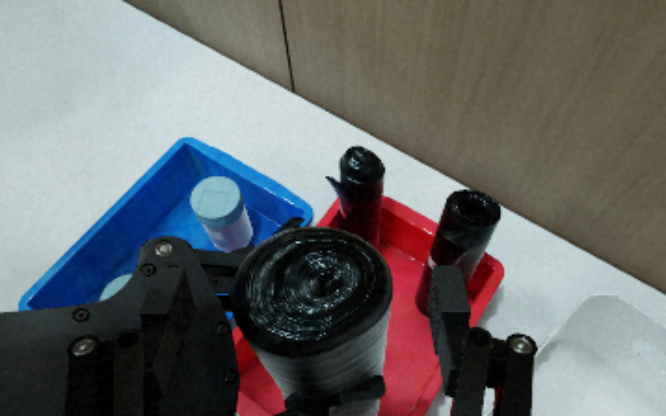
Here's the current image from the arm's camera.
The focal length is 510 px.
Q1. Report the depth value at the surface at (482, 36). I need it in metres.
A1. approx. 0.447 metres

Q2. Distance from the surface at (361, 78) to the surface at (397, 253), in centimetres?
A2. approx. 20.3 centimetres

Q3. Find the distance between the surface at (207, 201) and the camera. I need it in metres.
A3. approx. 0.514 metres

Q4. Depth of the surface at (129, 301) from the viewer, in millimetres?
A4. approx. 165 millimetres

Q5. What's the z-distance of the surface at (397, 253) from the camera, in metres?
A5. approx. 0.567 metres

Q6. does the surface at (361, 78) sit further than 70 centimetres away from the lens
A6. no

